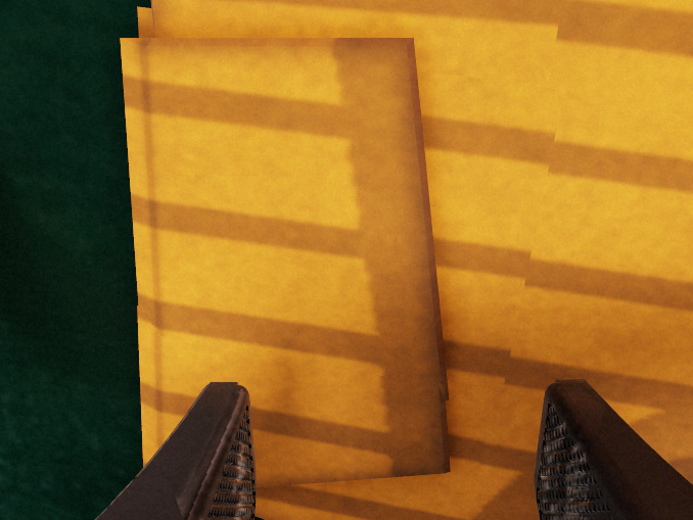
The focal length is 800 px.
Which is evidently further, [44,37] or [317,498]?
[317,498]

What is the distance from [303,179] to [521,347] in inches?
2.46

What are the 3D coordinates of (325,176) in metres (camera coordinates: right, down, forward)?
(-0.004, -0.017, 0.165)

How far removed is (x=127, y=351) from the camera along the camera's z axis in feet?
0.68

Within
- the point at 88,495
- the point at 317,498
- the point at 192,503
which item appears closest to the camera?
the point at 192,503

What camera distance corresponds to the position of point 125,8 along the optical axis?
16.7 cm

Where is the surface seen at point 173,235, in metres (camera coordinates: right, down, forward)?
(-0.038, -0.005, 0.178)

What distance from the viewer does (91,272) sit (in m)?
0.20

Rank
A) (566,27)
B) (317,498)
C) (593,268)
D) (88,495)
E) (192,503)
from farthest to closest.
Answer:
(88,495) → (317,498) → (593,268) → (566,27) → (192,503)

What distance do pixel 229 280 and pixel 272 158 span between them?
1.25 inches

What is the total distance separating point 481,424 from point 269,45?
101mm

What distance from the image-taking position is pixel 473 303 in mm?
177

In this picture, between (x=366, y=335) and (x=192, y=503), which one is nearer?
(x=192, y=503)

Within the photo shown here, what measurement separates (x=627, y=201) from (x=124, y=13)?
110mm

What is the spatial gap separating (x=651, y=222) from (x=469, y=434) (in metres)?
0.07

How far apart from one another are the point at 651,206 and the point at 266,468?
113 millimetres

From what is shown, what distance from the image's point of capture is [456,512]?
0.672 ft

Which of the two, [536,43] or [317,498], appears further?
[317,498]

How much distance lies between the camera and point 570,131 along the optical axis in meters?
0.16

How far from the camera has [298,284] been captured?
17.8 centimetres

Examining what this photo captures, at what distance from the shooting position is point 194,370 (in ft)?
0.64

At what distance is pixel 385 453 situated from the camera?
7.66 inches

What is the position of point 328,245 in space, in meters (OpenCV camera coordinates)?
(-0.004, -0.003, 0.172)
